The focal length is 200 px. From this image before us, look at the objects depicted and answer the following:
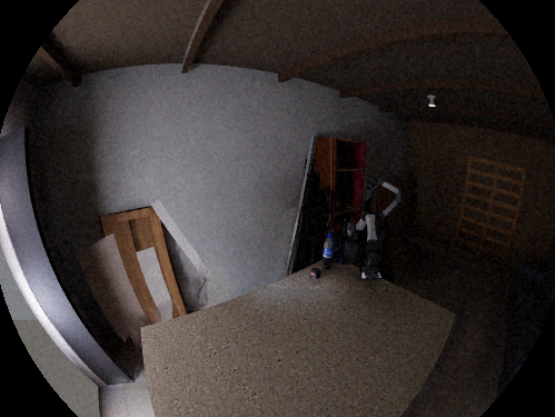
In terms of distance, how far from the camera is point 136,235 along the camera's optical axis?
128.7 cm

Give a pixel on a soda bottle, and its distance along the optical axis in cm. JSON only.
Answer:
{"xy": [326, 265], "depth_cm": 138.9}

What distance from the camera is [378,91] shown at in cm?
165.5

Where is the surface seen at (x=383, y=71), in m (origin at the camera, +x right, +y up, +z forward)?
(0.930, 1.211, 1.294)

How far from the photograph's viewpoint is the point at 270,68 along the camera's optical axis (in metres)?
1.476

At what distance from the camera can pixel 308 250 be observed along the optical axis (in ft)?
7.316

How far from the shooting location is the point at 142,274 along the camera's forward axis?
131.2 centimetres

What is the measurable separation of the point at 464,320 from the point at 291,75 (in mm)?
3281

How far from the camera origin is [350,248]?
1618 mm

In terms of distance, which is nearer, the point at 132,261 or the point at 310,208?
the point at 132,261

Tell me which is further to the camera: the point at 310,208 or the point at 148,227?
the point at 310,208

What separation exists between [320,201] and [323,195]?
71mm

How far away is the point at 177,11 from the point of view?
21.09 inches

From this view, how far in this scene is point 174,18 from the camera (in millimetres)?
582

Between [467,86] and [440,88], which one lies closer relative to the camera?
[467,86]

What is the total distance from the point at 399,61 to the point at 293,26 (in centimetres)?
88.2

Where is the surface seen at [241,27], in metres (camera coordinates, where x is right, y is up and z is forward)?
(-0.207, 1.042, 0.796)

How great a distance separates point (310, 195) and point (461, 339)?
2.422 meters
